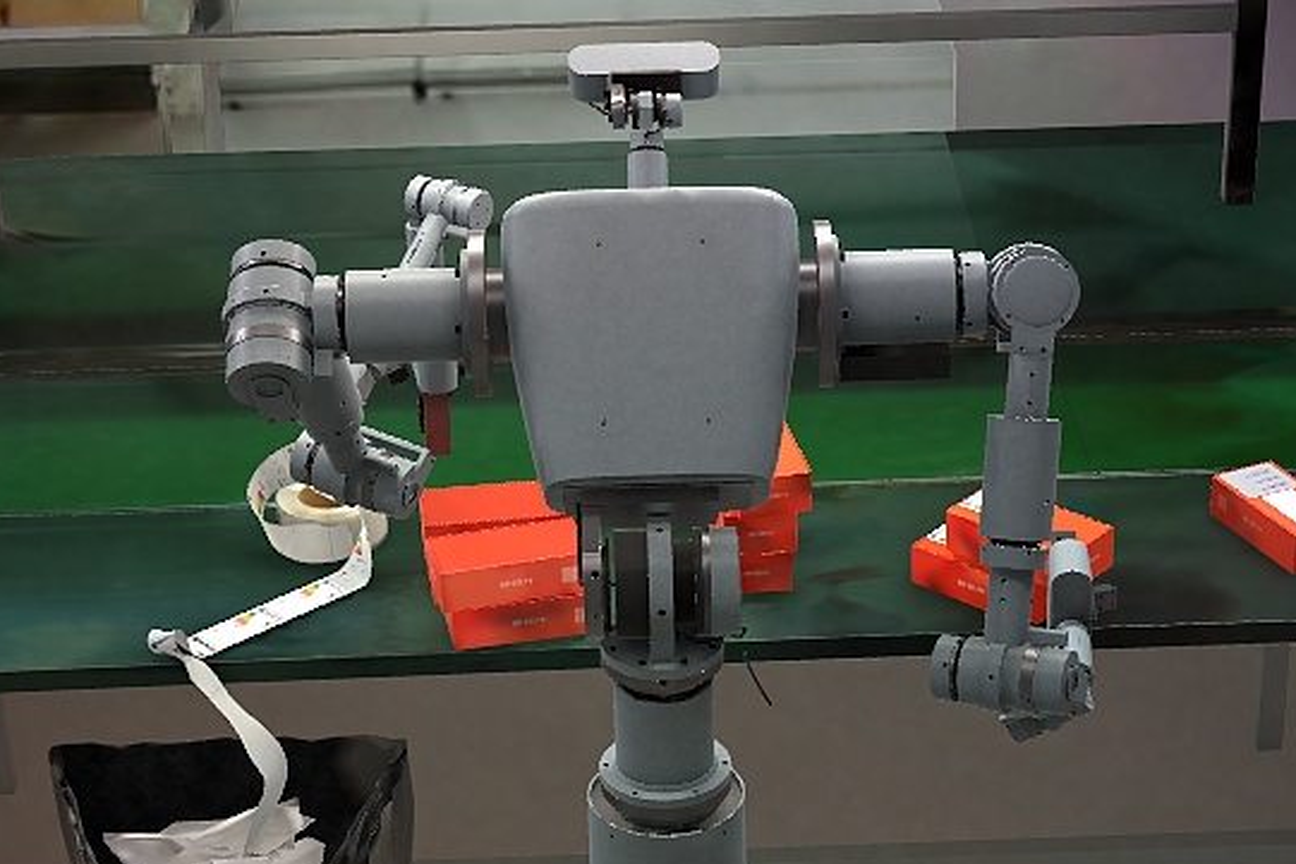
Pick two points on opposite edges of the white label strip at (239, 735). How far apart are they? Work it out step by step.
True size ~ 24.3 cm
Endpoints: (174, 631), (279, 799)
Size in pixels = sqrt((279 - 174)**2 + (799 - 631)**2) = 198 px
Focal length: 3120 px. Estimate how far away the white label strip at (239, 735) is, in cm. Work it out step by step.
Distance = focal length * true size / size in pixels = 3120 * 24.3 / 198 = 382.9 cm
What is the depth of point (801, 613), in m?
3.81
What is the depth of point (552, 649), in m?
3.75
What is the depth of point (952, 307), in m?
3.10
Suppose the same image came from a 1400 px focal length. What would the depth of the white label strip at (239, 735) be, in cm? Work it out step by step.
Distance = focal length * true size / size in pixels = 1400 * 24.3 / 198 = 171.8 cm
